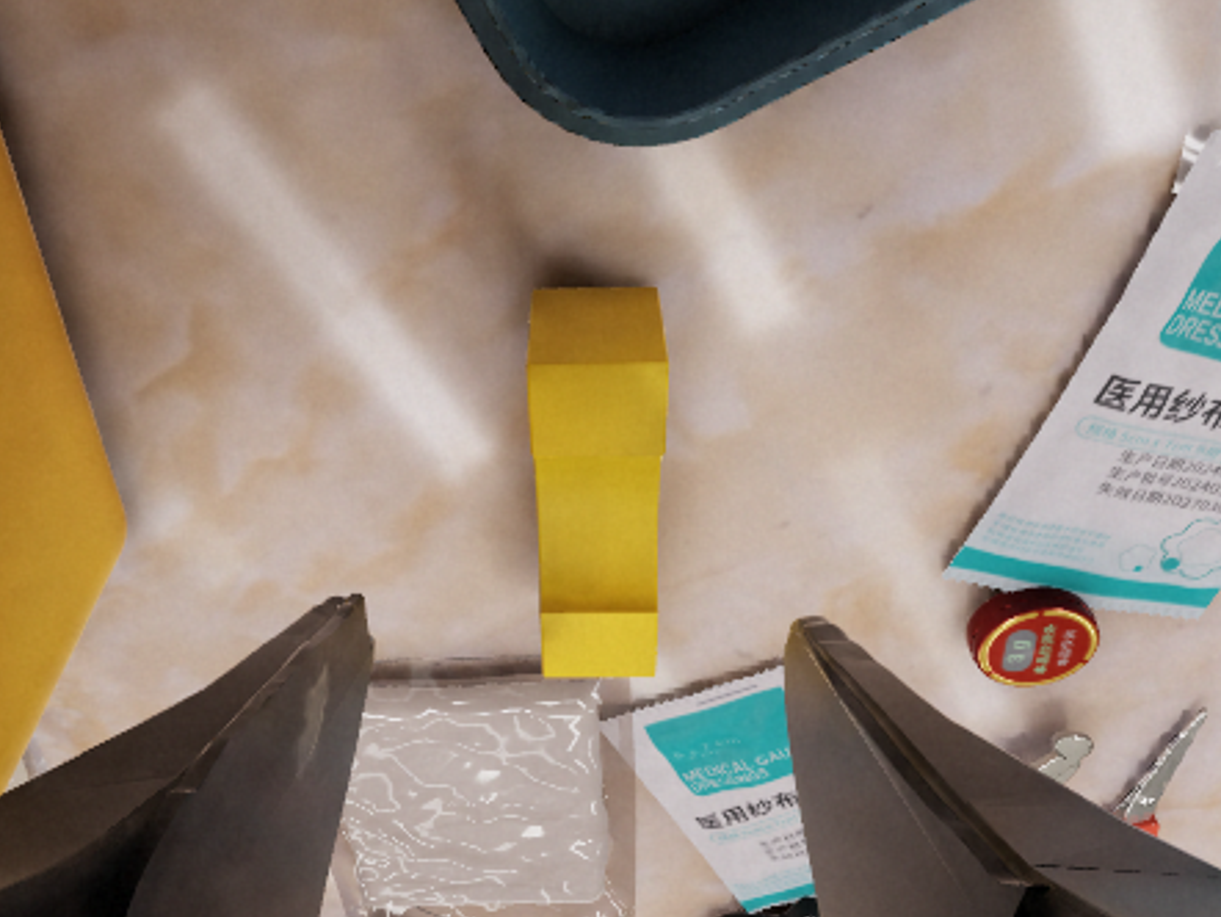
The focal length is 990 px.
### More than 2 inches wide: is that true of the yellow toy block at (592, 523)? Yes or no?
no

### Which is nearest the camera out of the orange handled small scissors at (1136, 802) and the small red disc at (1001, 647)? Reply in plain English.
The orange handled small scissors at (1136, 802) and the small red disc at (1001, 647) differ in depth, and the closer of them is the small red disc.

